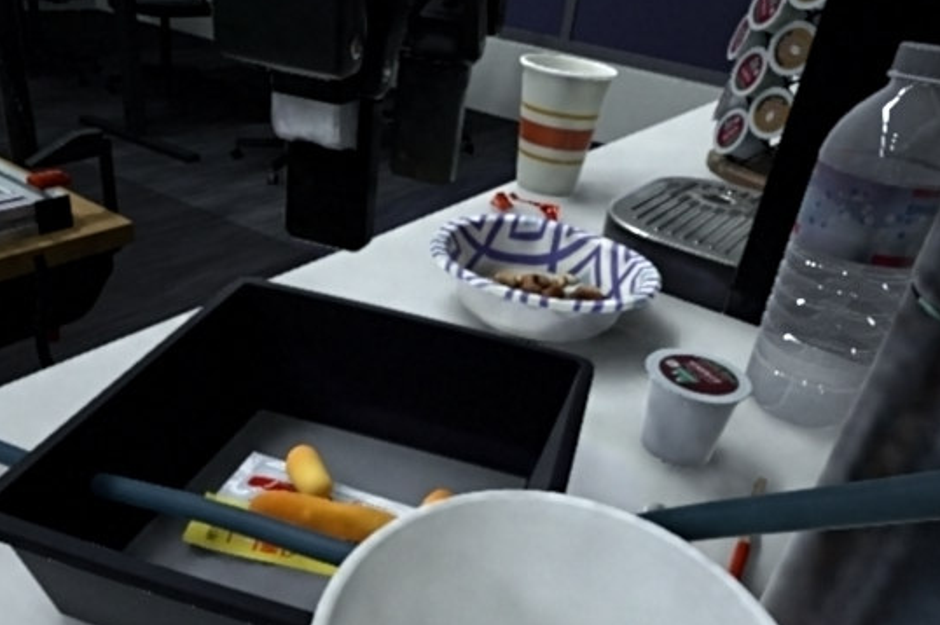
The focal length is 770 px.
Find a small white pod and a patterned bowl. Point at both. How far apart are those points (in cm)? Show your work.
Small white pod: pixel (684, 379), depth ≈ 36.5 cm
Patterned bowl: pixel (556, 243), depth ≈ 55.7 cm
Difference across the image ≈ 10.2 cm
Depth difference = 55.7 − 36.5 = 19.2 cm
Total distance = √(difference across the image² + depth difference²) = √(10.2² + 19.2²) = 21.7 cm
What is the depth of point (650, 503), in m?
0.35
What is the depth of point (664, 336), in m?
0.51
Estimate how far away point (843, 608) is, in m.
0.18
